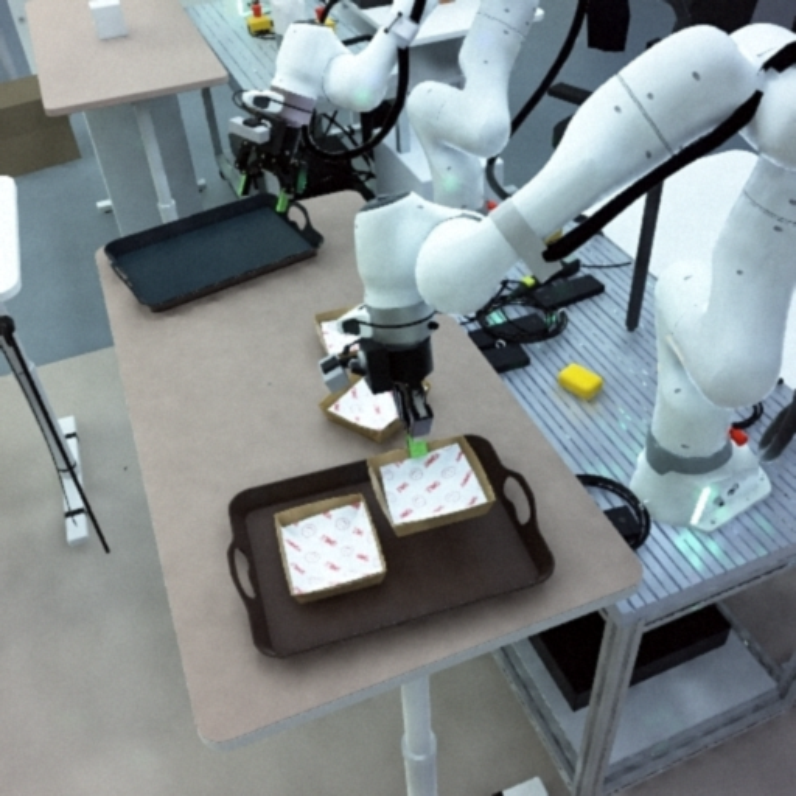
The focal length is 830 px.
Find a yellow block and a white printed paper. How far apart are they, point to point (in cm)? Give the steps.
Yellow block: at (574, 373), depth ≈ 155.1 cm
White printed paper: at (321, 538), depth ≈ 115.4 cm
Offset in the image plane ≈ 49.9 cm
Depth offset = 155.1 - 115.4 = 39.7 cm
Distance = sqrt(offset in the image plane^2 + depth offset^2) = sqrt(49.9^2 + 39.7^2) = 63.8 cm
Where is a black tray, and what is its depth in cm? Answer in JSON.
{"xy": [153, 261], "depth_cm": 173.6}
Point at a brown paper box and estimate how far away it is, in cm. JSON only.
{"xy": [377, 460], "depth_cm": 114.6}
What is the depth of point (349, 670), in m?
1.014
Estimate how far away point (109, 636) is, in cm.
211.4
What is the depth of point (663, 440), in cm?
123.9
